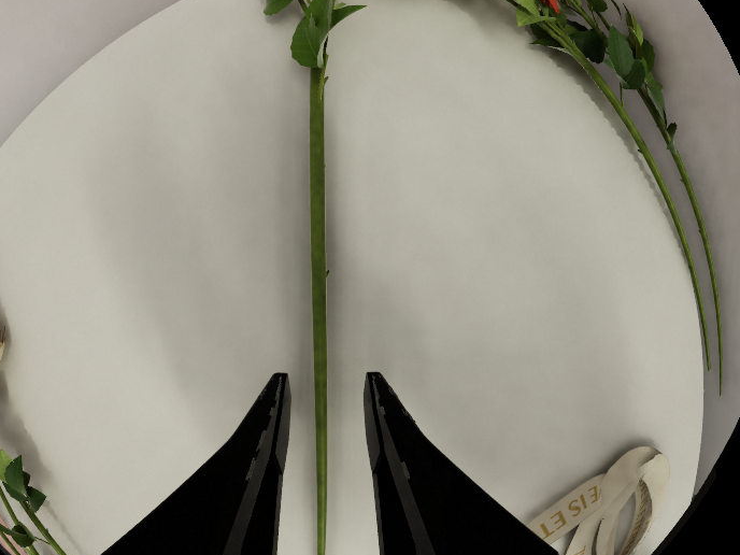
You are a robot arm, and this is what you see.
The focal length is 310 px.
By my estimate, pixel <269, 103> is 14.9 centimeters from the camera.
Along the tool axis, pixel <565, 83> sits beyond the tool tip by 11.7 centimeters.
The move that takes the tool tip to pixel <24, 156>, in its own frame, is 25.5 centimeters to the left, 7.6 centimeters up and 12.0 centimeters forward.
